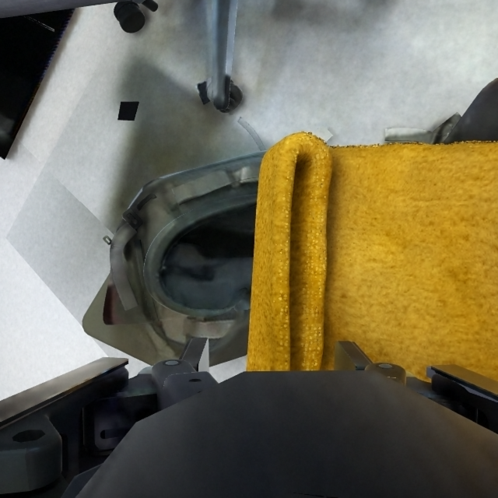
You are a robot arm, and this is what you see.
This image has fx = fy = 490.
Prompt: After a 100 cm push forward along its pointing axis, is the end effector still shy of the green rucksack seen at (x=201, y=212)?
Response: Nope.

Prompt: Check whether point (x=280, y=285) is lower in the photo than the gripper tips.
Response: Nope.

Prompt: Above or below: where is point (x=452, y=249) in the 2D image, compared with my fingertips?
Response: In the 2D image, point (x=452, y=249) is above the fingertips.

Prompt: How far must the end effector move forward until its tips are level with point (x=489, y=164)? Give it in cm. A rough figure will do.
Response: 1 cm or so.

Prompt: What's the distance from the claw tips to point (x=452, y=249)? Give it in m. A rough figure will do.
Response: I'd put it at 0.09 m.

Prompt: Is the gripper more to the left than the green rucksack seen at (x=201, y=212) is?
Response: Nope.

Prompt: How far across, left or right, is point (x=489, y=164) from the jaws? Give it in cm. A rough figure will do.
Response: Probably 9 cm right.

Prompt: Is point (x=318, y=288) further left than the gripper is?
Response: Nope.

